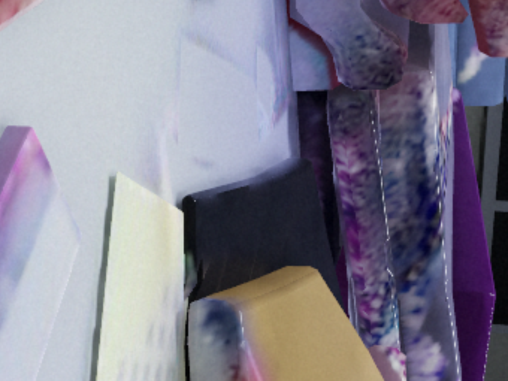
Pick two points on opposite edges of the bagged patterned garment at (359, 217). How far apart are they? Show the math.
Physical size ≈ 3.6 cm
Opposite edges: (339, 220), (386, 215)
Size in pixels = √((386 - 339)² + (220 - 215)²) = 47 px
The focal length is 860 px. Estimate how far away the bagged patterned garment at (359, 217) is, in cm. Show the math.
Depth = focal length × physical size / size in pixels = 860 × 3.6 / 47 = 65.9 cm
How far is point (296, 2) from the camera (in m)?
0.544
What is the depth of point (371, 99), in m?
0.586
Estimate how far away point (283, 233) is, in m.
0.475
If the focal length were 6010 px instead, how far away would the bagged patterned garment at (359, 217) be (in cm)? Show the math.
Depth = focal length × physical size / size in pixels = 6010 × 3.6 / 47 = 460.3 cm
